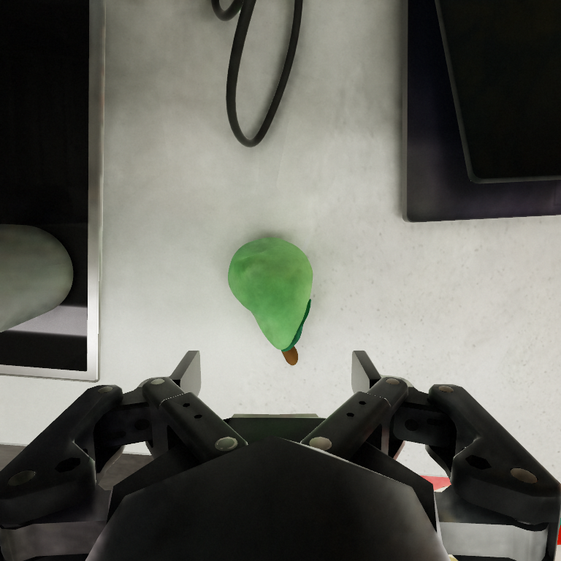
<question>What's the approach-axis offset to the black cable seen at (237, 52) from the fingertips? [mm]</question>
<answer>15 mm.</answer>
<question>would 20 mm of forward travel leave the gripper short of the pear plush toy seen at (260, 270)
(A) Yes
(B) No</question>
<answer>A</answer>
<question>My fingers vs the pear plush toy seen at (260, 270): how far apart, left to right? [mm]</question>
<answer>Left: 11 mm.</answer>
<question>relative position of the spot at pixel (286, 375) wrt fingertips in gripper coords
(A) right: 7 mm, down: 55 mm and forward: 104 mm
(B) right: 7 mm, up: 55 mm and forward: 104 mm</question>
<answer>A</answer>
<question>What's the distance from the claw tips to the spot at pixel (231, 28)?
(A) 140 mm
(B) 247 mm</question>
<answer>B</answer>
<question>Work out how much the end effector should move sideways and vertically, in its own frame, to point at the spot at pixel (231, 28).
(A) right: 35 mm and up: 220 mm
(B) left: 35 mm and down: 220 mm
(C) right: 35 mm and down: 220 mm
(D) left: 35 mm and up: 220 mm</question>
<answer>D</answer>
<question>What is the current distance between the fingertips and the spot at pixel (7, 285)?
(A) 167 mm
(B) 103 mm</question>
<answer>A</answer>
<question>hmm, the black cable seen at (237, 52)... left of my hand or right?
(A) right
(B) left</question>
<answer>B</answer>
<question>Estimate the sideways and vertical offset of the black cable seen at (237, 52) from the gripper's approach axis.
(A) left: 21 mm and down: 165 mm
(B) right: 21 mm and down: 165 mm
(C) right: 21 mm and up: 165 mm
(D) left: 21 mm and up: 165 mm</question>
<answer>D</answer>
